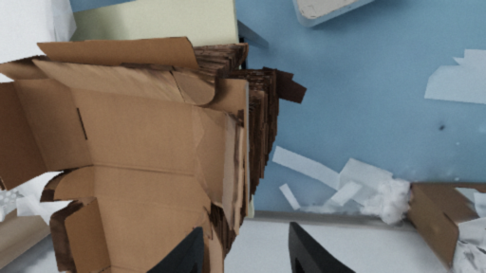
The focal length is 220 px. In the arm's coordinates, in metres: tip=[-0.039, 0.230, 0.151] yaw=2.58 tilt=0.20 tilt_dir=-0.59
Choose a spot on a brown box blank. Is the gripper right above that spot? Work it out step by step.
Brown box blank: pixel (46, 127)
Spot straight below the gripper: (277, 118)
Offset right in the picture ~ -0.229 m
Offset up in the picture ~ 0.018 m, after correcting for the viewing angle (in raw pixels, the point is below the landing spot)
Picture right, in the arm's axes = (cos(yaw), sin(yaw)) = (cos(2.58), sin(2.58)) = (-0.846, 0.533)
Picture up, in the arm's axes = (-sin(yaw), cos(yaw)) = (-0.533, -0.846)
Move = offset right * picture right + offset up * picture up = -0.229 * (-0.846, 0.533) + 0.018 * (-0.533, -0.846) = (0.184, -0.137) m
New position = tip + move = (-0.039, 0.230) + (0.184, -0.137) = (0.145, 0.093) m
Distance to move = sqrt(0.184**2 + (-0.137)**2) = 0.229 m
Lined up (within 0.02 m)? 0.229 >= 0.02, so no
